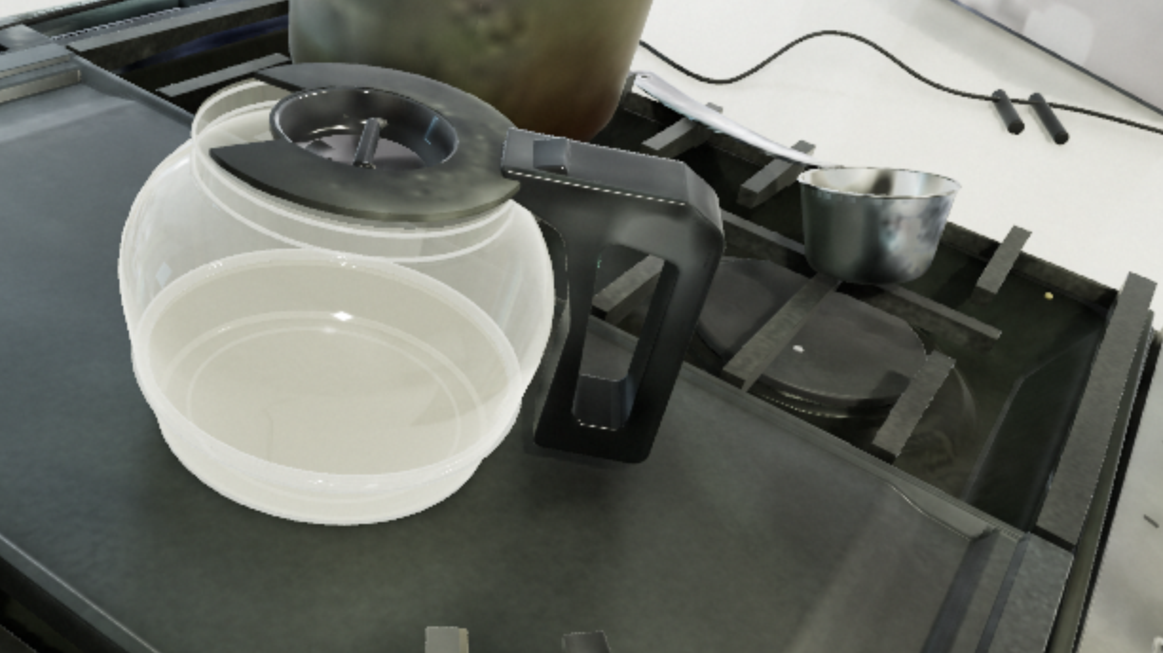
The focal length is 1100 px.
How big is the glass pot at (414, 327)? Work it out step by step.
Actual span: about 16.3 cm
Edges: (125, 222), (667, 401)
Span in pixels = sqrt((667 - 125)^2 + (401 - 222)^2) = 571 px
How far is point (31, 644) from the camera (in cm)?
32.7
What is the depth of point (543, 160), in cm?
29.6
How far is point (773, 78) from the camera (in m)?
0.780
